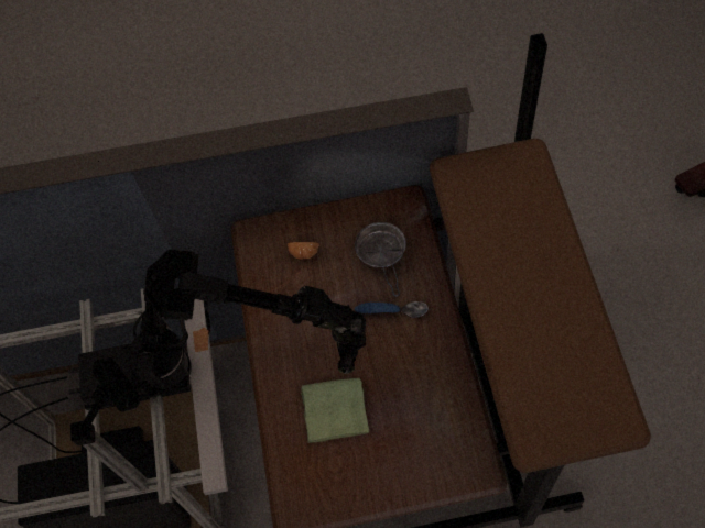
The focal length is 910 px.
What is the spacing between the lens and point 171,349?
5.304ft

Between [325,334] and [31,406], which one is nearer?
[325,334]

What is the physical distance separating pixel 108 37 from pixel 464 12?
113.6cm

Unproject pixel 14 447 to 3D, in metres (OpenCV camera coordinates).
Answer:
(-0.859, 0.467, 2.326)

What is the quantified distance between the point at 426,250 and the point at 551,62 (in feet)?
4.004

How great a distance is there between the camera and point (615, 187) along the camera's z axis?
2549 mm

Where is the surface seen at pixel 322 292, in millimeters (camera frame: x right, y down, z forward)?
(-48, 45, 1452)

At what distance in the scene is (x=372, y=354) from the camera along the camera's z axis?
169.9 cm

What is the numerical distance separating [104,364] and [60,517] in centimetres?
62.9

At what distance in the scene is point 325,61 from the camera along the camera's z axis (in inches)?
111.17

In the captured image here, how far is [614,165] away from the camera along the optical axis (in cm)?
258.1

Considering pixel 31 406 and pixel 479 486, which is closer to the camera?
pixel 479 486

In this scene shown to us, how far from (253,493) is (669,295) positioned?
118.0cm

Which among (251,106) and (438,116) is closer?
(438,116)

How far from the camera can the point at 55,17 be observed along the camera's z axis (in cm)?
298.5

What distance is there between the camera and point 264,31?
9.499 ft

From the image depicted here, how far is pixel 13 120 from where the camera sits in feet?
9.198
